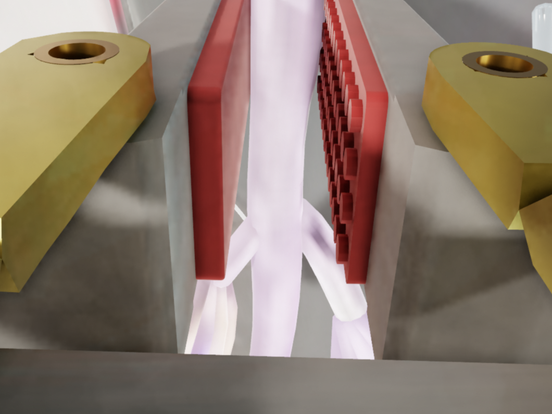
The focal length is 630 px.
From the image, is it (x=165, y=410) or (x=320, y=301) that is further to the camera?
(x=320, y=301)

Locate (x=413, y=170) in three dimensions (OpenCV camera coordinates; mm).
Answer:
(10, -3, 45)

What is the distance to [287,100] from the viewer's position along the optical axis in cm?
10.7

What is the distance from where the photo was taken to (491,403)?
0.025 m

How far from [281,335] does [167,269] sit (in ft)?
0.274

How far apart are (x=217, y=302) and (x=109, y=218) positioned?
81 mm

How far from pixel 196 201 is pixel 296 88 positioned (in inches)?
1.98

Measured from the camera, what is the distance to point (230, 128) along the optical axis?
0.222 feet

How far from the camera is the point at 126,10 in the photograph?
176mm

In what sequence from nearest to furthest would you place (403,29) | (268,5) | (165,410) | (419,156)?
(165,410) → (419,156) → (403,29) → (268,5)

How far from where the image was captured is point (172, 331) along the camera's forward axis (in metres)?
0.053

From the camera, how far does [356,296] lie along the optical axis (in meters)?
0.132

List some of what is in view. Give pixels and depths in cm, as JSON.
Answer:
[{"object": "white translucent cylinder", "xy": [543, 20], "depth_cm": 15.3}]

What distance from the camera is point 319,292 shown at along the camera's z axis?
21.8 cm

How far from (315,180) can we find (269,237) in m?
0.078

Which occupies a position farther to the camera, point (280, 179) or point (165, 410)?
point (280, 179)

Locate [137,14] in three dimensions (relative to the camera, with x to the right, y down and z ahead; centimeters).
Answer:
(-3.9, -5.4, 17.6)

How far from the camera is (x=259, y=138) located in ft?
0.364
